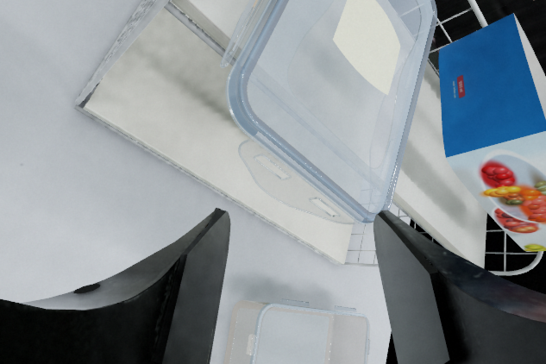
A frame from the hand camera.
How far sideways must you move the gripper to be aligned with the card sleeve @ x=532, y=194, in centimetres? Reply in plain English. The lateral offset of the card sleeve @ x=532, y=194 from the gripper fingertips is 15.2 cm to the right.
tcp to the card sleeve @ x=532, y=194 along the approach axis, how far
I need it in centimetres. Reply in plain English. The along-axis distance from the fingertips to the card sleeve @ x=532, y=194 works out to 5.4 cm.
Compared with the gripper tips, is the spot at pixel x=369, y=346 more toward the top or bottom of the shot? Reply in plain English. The spot at pixel x=369, y=346 is nearer the bottom of the shot than the gripper tips.
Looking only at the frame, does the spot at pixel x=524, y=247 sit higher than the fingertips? No.
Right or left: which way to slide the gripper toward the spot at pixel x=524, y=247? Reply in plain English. With respect to the fingers, the spot at pixel x=524, y=247 is located on the right.
